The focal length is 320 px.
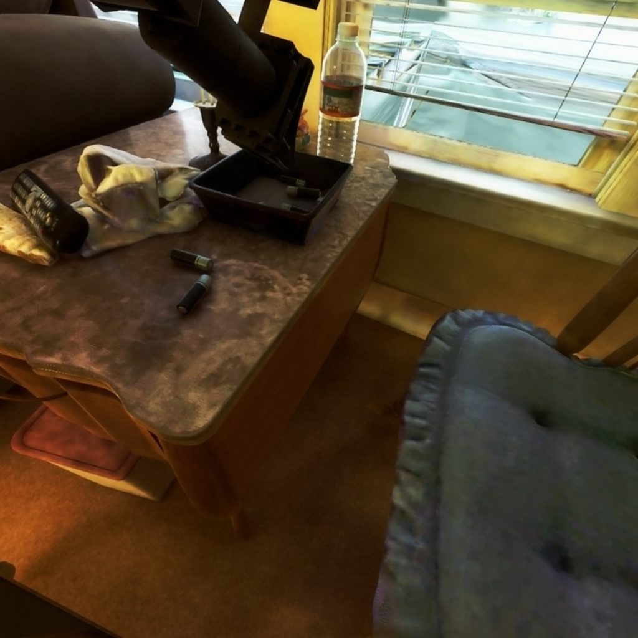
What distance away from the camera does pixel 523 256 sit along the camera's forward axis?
771 millimetres

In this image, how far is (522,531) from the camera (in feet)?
1.01

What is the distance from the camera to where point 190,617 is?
1.936ft

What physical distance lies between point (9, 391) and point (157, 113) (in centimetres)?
81.9

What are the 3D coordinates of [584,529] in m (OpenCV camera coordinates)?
(0.261, 0.207, 0.315)

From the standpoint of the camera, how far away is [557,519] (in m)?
0.32

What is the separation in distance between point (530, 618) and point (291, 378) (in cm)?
31.7

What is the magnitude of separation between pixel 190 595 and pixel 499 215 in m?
1.00

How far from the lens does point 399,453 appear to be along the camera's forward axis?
36.6cm

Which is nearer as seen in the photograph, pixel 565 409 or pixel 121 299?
pixel 121 299

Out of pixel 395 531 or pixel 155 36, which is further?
pixel 395 531

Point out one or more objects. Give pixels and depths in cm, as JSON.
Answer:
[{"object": "black remote control", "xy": [33, 190], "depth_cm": 38.0}, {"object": "white cloth", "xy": [133, 194], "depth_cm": 36.3}, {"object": "battery", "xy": [192, 261], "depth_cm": 36.1}, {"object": "clear plastic bottle", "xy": [332, 134], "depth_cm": 49.4}, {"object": "rocking chair", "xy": [582, 333], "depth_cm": 42.8}]

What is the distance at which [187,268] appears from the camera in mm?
370

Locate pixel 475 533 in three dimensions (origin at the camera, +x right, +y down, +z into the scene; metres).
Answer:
(0.148, 0.203, 0.303)

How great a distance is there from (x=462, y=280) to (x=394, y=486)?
694 millimetres

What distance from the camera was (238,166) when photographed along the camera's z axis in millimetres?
474

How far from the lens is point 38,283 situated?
0.34m

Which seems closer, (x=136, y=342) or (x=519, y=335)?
(x=136, y=342)
